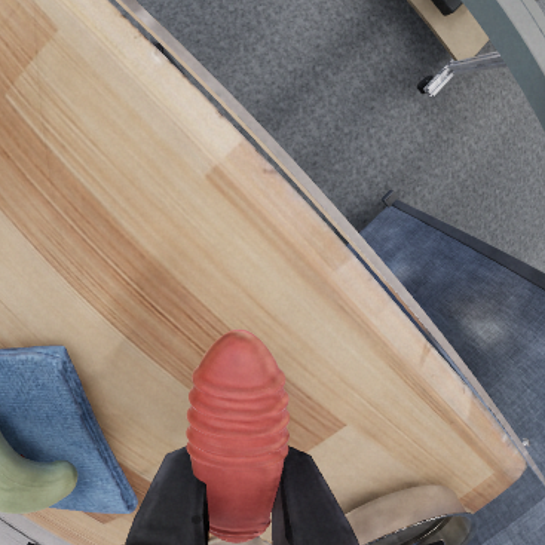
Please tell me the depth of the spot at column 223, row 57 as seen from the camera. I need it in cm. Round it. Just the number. 61
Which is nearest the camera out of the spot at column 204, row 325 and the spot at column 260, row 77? spot at column 204, row 325
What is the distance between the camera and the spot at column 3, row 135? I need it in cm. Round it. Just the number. 10
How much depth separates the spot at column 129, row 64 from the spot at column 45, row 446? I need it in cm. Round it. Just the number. 4
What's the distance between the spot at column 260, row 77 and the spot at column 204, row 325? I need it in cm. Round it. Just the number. 62
